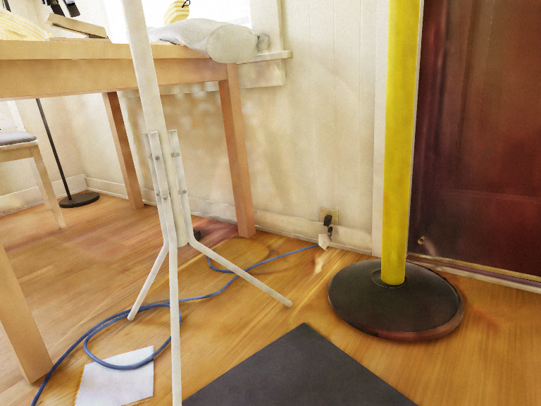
From the camera, the chair at <28, 149> is more distant than the white coat rack at <155, 147> by 86 centimetres.
The distance between the lens and the barrier post at <417, 298> is 86 centimetres.
The direct distance between the surface at <191, 401> and the chair at <28, 149> works out to 144 centimetres.
From the viewpoint of this photo, the floor lamp at <84, 200> is 203 centimetres away.
